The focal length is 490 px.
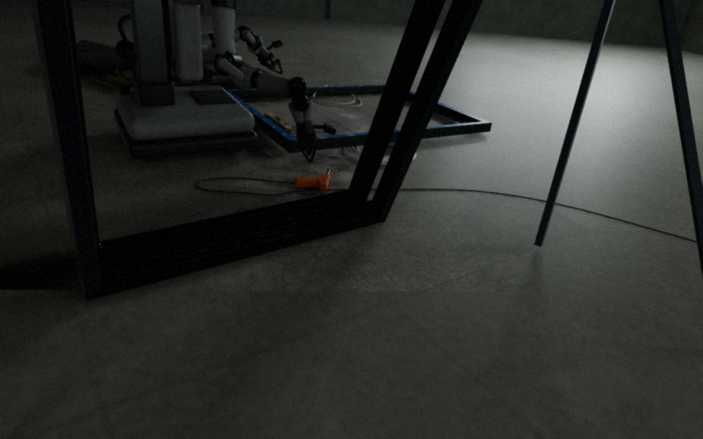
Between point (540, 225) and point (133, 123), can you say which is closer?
point (540, 225)

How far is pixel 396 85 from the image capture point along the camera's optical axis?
138.8cm

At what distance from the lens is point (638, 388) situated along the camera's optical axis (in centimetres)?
106.8

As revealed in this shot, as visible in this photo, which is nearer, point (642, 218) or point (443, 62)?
point (443, 62)

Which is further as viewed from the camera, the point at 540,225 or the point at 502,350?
the point at 540,225

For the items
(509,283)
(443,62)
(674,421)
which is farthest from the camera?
(509,283)

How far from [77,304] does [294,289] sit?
0.504 meters

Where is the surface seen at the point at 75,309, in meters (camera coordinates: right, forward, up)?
(-0.634, 1.127, -0.207)

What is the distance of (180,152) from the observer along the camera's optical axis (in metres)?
1.867

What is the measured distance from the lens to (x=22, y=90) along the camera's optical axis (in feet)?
8.385

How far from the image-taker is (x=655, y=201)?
200.7 centimetres

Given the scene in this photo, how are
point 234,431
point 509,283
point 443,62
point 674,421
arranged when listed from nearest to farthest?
point 234,431, point 674,421, point 443,62, point 509,283

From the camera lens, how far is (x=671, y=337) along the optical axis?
1.234 metres

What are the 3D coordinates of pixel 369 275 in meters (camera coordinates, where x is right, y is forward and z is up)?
(0.048, 1.355, -0.154)

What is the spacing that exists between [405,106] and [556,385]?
216.6 centimetres

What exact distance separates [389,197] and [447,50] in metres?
0.495

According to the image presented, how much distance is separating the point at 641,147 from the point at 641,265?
140.5 centimetres

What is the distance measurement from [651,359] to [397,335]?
603 millimetres

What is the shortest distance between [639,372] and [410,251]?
2.144ft

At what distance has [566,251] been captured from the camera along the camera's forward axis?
5.163 feet

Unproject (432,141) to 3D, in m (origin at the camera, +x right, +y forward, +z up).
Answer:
(0.397, 2.421, 0.384)

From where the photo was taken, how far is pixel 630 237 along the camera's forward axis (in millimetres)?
1700

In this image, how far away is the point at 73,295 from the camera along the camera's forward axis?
117.1 cm
